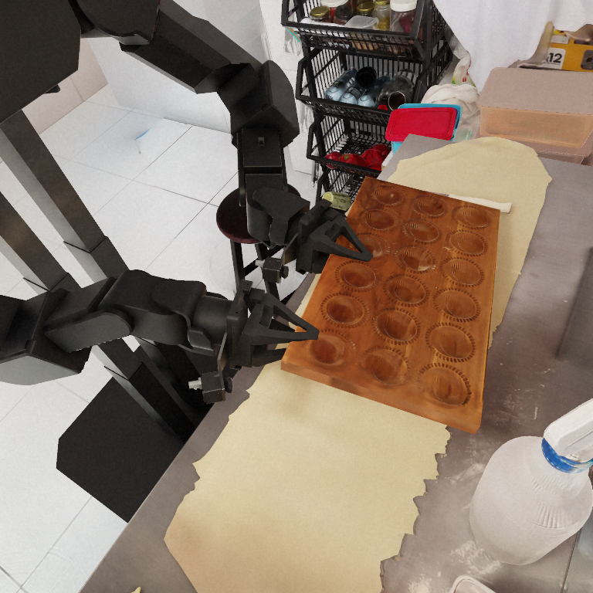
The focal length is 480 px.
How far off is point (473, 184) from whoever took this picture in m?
0.868 m
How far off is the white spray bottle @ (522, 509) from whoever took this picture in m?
0.389 m
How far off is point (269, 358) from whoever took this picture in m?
0.575 m
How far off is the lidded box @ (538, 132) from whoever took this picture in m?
1.005 m
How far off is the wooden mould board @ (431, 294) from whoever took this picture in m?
0.625 m
